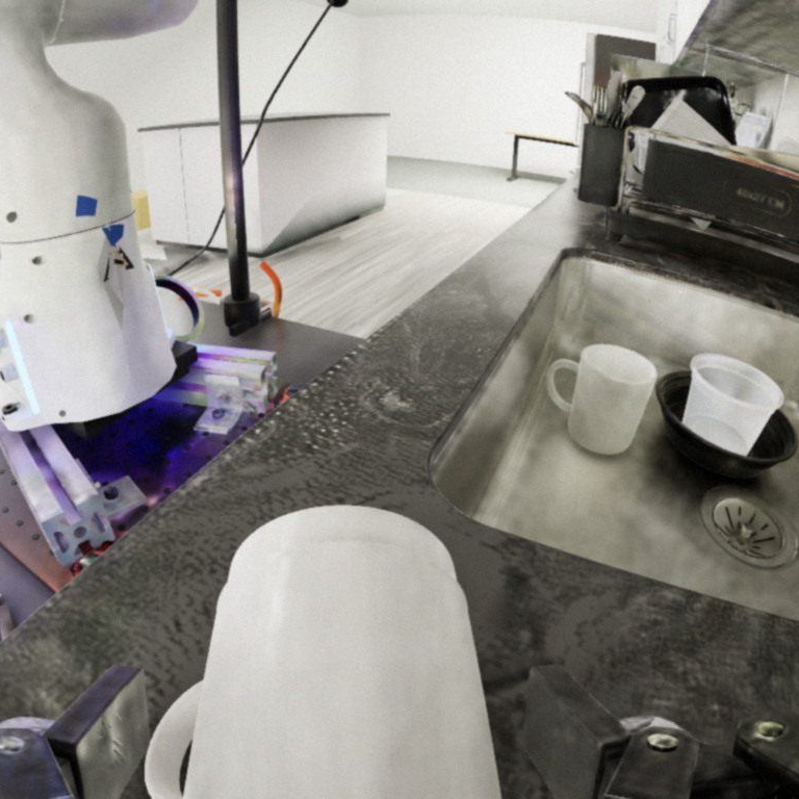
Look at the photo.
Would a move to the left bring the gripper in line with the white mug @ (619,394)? no
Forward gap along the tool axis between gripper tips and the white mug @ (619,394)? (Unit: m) 0.319 meters
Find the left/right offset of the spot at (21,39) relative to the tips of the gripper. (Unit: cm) 19.4 centimeters to the left
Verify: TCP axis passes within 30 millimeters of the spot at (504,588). no
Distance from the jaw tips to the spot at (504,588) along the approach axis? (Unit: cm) 7.2 centimeters
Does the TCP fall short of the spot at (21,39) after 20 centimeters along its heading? no
